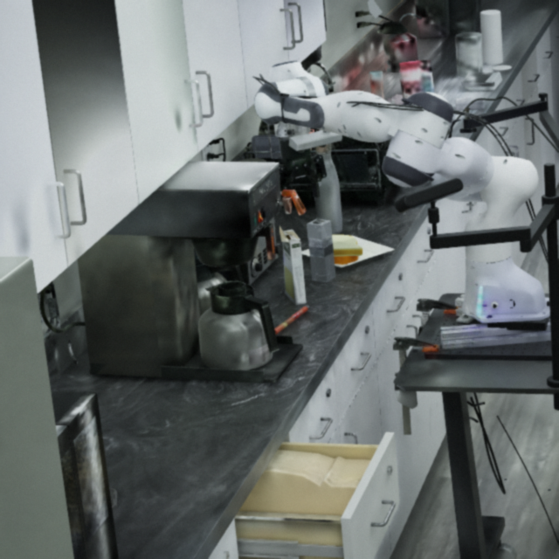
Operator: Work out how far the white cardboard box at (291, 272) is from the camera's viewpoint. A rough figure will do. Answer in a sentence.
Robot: Seen from the camera, the white cardboard box at (291, 272) lies at a depth of 4.4 m.
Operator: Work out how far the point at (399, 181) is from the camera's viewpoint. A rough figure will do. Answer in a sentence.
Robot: Seen from the camera, the point at (399, 181) lies at a depth of 4.0 m.
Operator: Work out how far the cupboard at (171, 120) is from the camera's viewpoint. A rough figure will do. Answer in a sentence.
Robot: Seen from the camera, the cupboard at (171, 120) lies at a depth of 3.9 m.
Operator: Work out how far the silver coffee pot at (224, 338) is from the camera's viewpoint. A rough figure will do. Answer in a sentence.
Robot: Seen from the camera, the silver coffee pot at (224, 338) lies at a depth of 4.0 m.
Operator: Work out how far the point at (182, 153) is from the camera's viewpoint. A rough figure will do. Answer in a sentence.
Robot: Seen from the camera, the point at (182, 153) lies at a depth of 4.0 m.
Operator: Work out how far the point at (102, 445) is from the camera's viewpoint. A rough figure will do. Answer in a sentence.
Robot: Seen from the camera, the point at (102, 445) lies at a depth of 3.1 m.
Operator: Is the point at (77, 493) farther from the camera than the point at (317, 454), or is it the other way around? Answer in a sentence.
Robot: Of the point at (77, 493) and the point at (317, 454), the more remote from the camera is the point at (317, 454).
